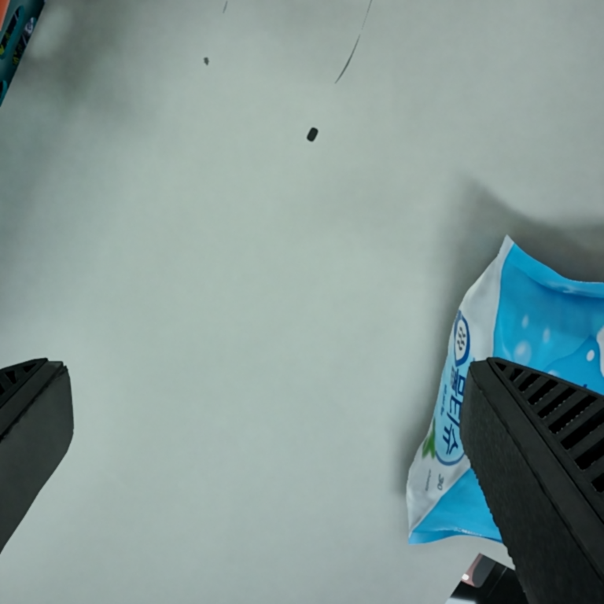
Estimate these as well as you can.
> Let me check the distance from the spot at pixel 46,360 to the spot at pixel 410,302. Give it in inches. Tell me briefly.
Going straight from the spot at pixel 46,360 to the spot at pixel 410,302 covers 6.9 inches.
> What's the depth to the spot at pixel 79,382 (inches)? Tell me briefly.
The spot at pixel 79,382 lies at roughly 9.8 inches from the camera.
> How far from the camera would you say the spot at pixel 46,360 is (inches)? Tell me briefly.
The depth of the spot at pixel 46,360 is 4.8 inches.
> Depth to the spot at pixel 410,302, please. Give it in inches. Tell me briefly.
The z-distance from the camera to the spot at pixel 410,302 is 9.9 inches.
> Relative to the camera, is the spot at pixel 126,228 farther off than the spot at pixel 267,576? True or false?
False
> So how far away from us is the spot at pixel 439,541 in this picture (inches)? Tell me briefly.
The range from the camera to the spot at pixel 439,541 is 10.9 inches.
